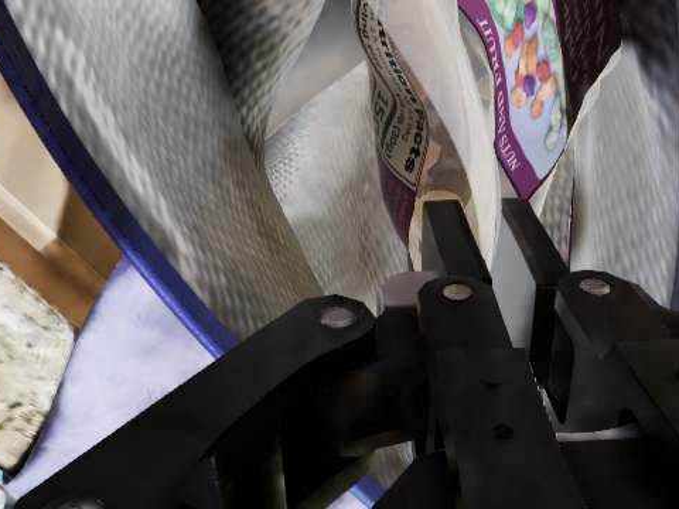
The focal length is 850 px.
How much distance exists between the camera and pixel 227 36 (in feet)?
1.60

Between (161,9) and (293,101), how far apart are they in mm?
187

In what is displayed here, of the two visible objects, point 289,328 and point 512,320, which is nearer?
point 289,328

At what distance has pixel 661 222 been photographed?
0.24 meters

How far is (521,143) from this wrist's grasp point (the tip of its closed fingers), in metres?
0.05

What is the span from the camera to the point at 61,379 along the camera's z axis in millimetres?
452

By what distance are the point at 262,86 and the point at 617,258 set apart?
0.894ft

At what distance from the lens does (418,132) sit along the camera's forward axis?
0.19 m

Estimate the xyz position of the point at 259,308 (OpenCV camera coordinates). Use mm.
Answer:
(-28, 19, 293)

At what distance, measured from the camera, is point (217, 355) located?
23.4cm

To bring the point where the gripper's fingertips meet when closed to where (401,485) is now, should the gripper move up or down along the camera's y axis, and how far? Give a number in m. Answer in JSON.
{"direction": "down", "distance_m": 0.028}

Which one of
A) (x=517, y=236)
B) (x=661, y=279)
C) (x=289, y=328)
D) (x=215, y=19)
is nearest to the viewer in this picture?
(x=289, y=328)

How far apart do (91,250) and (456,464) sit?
0.51 meters

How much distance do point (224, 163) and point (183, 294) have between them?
179mm

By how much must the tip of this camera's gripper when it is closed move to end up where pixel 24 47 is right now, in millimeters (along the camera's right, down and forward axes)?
(-98, -45, 22)

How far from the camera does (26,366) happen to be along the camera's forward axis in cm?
45.0

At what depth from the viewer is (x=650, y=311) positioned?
0.397ft

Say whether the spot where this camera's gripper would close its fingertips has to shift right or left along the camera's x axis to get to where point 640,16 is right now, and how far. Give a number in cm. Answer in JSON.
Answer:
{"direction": "right", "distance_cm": 5.2}

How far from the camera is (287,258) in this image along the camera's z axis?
1.348 feet

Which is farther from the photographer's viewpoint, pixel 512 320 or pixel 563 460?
pixel 512 320

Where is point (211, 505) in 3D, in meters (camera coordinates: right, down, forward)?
(-0.013, 0.026, 0.088)

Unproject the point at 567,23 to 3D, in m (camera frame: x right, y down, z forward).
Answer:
(0.062, -0.062, 0.227)

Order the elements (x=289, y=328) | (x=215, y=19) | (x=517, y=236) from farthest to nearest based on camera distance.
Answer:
(x=215, y=19) > (x=517, y=236) > (x=289, y=328)

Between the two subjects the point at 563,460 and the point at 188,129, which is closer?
the point at 563,460

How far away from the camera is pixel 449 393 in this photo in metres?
0.10

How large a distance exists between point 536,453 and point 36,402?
1.392 feet
